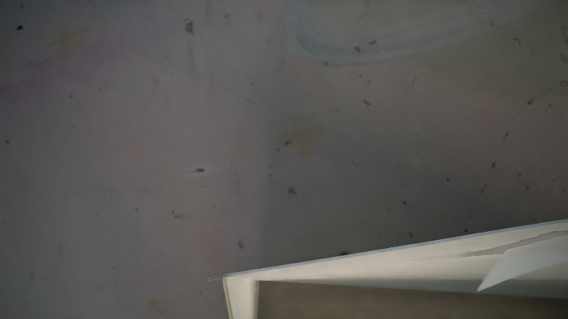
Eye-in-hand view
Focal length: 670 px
So how much further back is the point at (69, 60) than the point at (513, 233), then? Give it in centimeters. Reply in plain English.
27.3 cm behind.
How far away does the point at (182, 13) sit from the point where this was shot? Give it in centimeters. Reply in plain English.
Looks like 35.6 cm.
does the camera sit more than 20 cm from the point at (557, 218)
Reply YES or NO.
YES
What is the depth value of the point at (230, 161)? Give it in centimeters. Reply in plain English.
34.4 cm, roughly.
What's the distance from my viewpoint to the point at (72, 301)? Give it in centimeters. Reply in plain English.
Depth: 33.4 cm.
Find the real distance, not the image one, between the point at (69, 60) and the point at (72, 301). Give it in centimeters. Reply in plain English.
Around 12.5 cm, point to point.
Calculate the distance from the point at (513, 233) to the point at (182, 13). Give it in centimeters. Reply in plain English.
roughly 30.1 cm
At what distance from the camera does the point at (154, 12) appear? Give it in centimeters. Reply in plain English.
Roughly 35.6 cm from the viewpoint.
